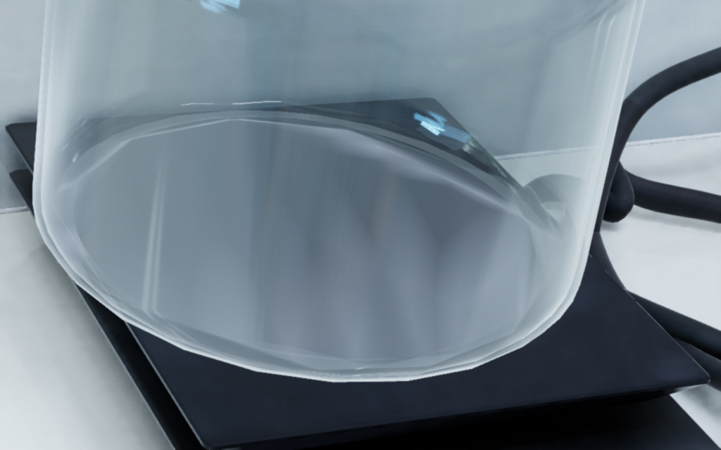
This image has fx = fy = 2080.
In this image, the depth of the spot at x=710, y=40 is roughly 59.1 cm.
The distance between the lens and the spot at x=323, y=442 is 42.0 cm.
From the viewpoint of this photo, the spot at x=120, y=349 is 44.6 cm away.
The real-world distance between the spot at x=710, y=40 and the spot at x=30, y=62 is approximately 20.1 cm.
